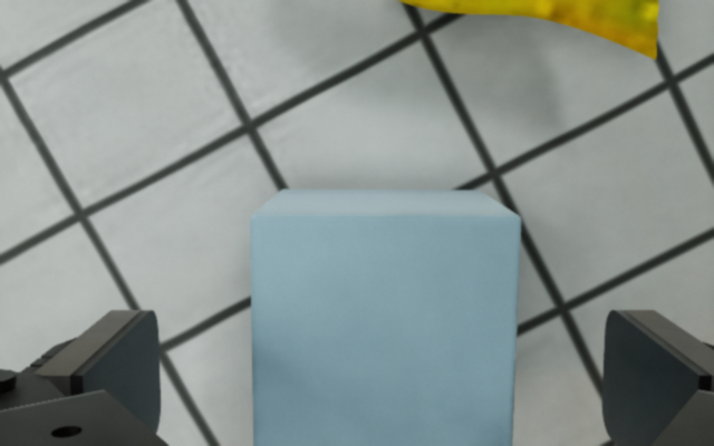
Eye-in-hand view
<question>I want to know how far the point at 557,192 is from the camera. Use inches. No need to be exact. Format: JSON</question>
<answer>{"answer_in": 8}</answer>
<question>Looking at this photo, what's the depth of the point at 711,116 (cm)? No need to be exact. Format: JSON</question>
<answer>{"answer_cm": 19}</answer>
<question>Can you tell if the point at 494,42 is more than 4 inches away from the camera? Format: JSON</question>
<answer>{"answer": true}</answer>
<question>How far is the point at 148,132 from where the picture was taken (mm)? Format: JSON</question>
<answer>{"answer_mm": 193}</answer>
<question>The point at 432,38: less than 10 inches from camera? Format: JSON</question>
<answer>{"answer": true}</answer>
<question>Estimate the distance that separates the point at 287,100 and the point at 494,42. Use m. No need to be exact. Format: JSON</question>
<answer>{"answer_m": 0.05}</answer>
